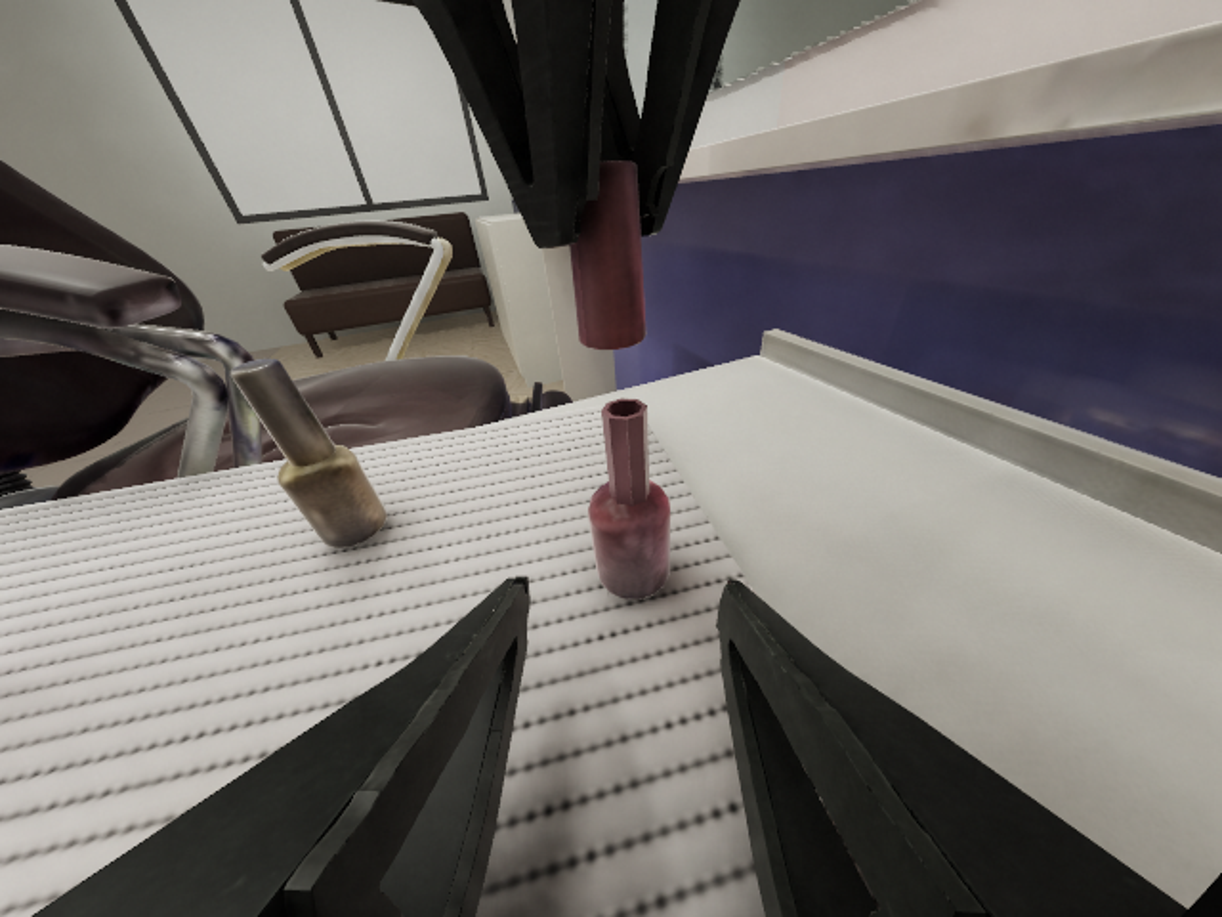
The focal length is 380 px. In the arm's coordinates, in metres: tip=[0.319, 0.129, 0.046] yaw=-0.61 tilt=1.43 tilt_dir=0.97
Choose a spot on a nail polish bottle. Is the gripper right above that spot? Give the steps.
Nail polish bottle: pixel (317, 497)
Spot straight below the gripper: (628, 658)
Offset right in the picture ≈ -0.117 m
Offset up in the picture ≈ 0.049 m
Picture right, in the arm's axes = (cos(yaw), sin(yaw)) = (cos(-0.61), sin(-0.61)) = (0.820, -0.573)
Picture up, in the arm's axes = (-sin(yaw), cos(yaw)) = (0.573, 0.820)
Move = offset right × picture right + offset up × picture up = -0.117 × (0.820, -0.573) + 0.049 × (0.573, 0.820) = (-0.068, 0.107) m
Goal = tip + move = (0.319, 0.129) + (-0.068, 0.107) = (0.251, 0.236) m
Distance to move = √((-0.068)² + 0.107²) = 0.127 m
Lined up (within 0.02 m)? 0.127 ≥ 0.02, so no
